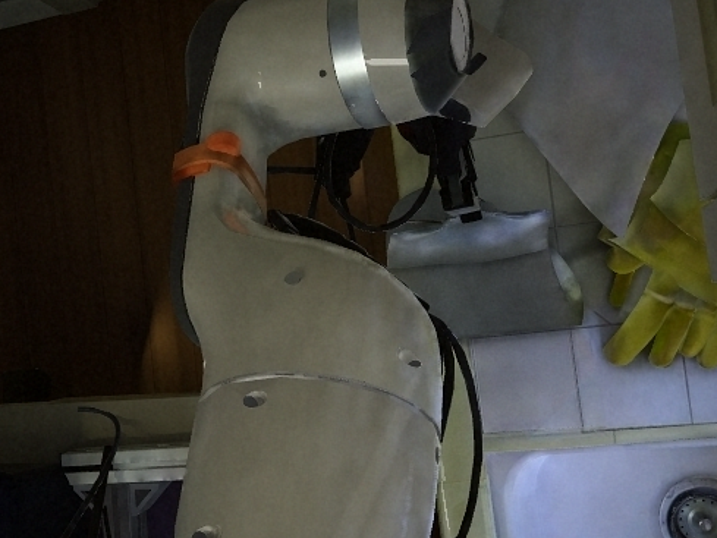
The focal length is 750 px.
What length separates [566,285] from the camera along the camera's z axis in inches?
31.60

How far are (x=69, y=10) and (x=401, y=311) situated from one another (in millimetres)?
2012

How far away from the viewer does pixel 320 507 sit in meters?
0.267

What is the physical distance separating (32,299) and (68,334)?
0.482ft

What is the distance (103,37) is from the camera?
2013mm

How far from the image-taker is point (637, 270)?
78.8cm

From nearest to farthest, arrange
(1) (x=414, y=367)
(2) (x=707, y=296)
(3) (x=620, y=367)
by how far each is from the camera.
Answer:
1. (1) (x=414, y=367)
2. (2) (x=707, y=296)
3. (3) (x=620, y=367)

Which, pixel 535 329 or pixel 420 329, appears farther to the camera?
pixel 535 329

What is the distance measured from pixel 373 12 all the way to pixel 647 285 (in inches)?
17.88

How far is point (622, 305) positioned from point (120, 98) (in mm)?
1588

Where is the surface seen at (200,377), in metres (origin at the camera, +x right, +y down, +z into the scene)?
(-0.406, 0.278, 1.918)

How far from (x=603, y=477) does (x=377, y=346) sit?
2.521 feet

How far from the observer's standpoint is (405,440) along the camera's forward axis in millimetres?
295

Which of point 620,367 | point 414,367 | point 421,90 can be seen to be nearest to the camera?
point 414,367

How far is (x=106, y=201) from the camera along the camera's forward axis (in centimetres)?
200.0

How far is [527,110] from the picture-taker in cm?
78.4

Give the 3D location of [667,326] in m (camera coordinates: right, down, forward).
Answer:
(0.308, 0.057, 0.744)

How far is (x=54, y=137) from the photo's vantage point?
204.6cm

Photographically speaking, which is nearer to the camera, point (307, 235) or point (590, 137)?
point (307, 235)

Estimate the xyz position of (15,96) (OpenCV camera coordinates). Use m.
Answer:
(-0.954, -0.481, 2.082)

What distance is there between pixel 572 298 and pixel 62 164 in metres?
1.644

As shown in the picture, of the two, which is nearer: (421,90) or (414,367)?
(414,367)

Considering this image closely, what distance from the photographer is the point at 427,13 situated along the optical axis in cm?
43.4
